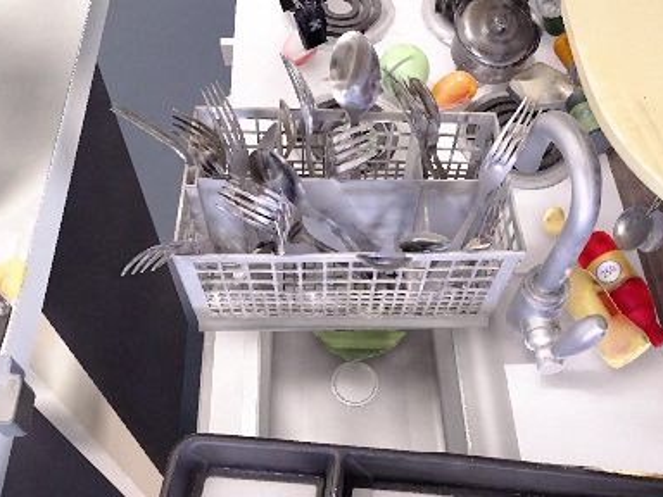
Question: What's the camera depth reading for the silver fork @ column 220, row 161?
Answer: 0.464 m

Question: Depth estimate for the tap lever @ column 577, row 340, please.
Answer: 0.482 m

Question: Find the distance between the silver cutlery @ column 328, row 149 and the camera.
Answer: 0.473 m

Question: Give the depth of point column 606, row 94 relative to the camera.
Answer: 0.392 m

Question: Is the small metal lid @ column 492, row 26 or the tap spout @ column 587, row 190 the nearer one?
Answer: the tap spout

